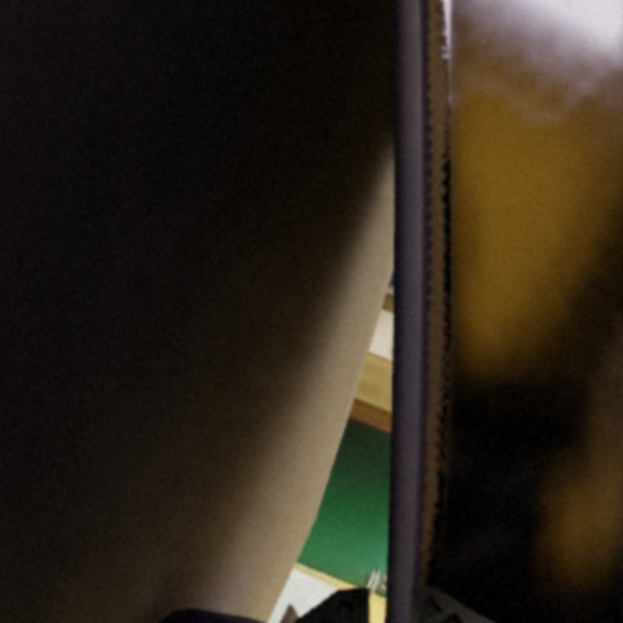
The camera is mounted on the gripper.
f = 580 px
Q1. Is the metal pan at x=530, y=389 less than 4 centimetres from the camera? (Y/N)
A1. N

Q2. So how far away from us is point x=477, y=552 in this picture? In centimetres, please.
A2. 7.4 centimetres

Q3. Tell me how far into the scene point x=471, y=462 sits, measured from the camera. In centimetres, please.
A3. 7.4 centimetres

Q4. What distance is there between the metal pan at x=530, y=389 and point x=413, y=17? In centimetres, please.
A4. 4.8 centimetres

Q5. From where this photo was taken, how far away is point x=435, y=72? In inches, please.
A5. 2.8 inches

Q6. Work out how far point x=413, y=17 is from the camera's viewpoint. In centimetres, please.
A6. 5.6 centimetres

